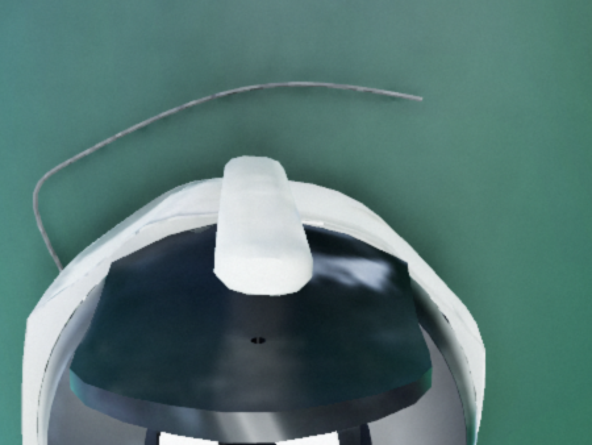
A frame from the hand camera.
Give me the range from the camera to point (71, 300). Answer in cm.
19.9
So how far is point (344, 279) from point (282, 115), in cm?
8.6
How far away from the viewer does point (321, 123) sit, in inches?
10.0
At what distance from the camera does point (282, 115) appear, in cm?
25.2
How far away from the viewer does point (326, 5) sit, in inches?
9.7
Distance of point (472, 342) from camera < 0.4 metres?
yes
